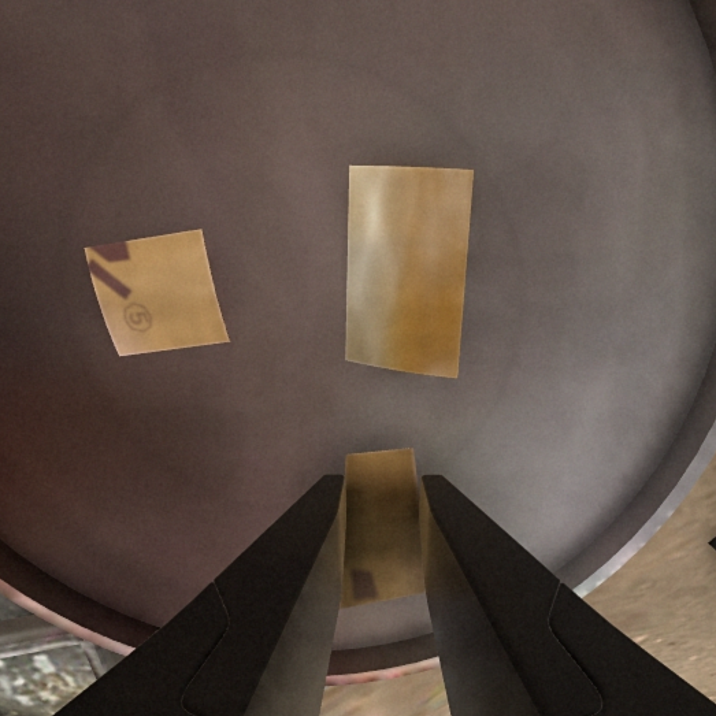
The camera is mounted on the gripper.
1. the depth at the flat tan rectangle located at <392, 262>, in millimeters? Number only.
100
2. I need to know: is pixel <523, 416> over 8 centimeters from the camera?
Yes
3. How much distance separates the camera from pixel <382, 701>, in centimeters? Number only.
19.3
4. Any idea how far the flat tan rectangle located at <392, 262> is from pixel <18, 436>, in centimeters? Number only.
10.1
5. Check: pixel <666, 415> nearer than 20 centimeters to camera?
Yes
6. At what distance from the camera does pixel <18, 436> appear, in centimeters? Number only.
10.9
